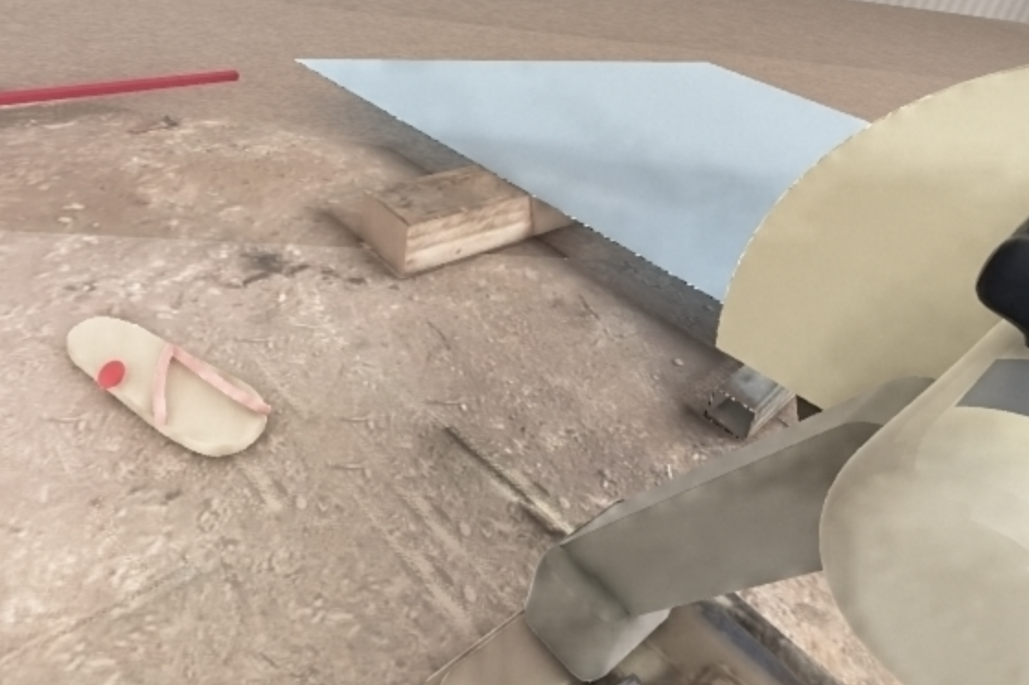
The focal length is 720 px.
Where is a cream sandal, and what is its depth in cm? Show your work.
Location: (184, 391)
Opposite edges: (145, 421), (182, 351)
Span in pixels = √((182 - 145)² + (421 - 351)²) = 79 px
Physical span ≈ 8.2 cm
Depth = focal length · physical span / span in pixels = 720 · 8.2 / 79 = 74.7 cm
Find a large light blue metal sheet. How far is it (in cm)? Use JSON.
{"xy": [645, 150], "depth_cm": 130.0}
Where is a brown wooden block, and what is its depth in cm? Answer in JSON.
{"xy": [455, 207], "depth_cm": 100.2}
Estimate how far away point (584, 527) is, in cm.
49.3
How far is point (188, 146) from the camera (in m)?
1.228
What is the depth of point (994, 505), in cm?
19.2
